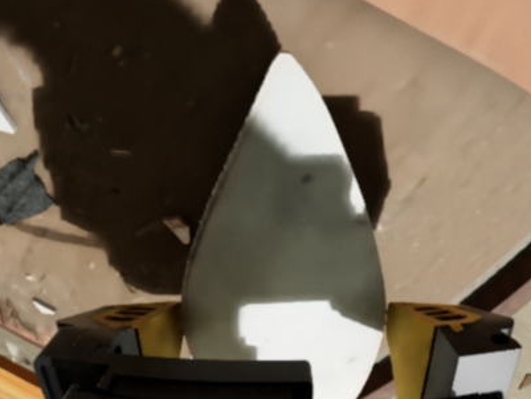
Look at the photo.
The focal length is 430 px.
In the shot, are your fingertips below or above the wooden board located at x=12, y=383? above
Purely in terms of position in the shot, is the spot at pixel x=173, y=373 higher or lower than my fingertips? lower
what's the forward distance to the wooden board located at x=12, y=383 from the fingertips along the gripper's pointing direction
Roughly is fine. 3in
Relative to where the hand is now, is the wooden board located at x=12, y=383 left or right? left
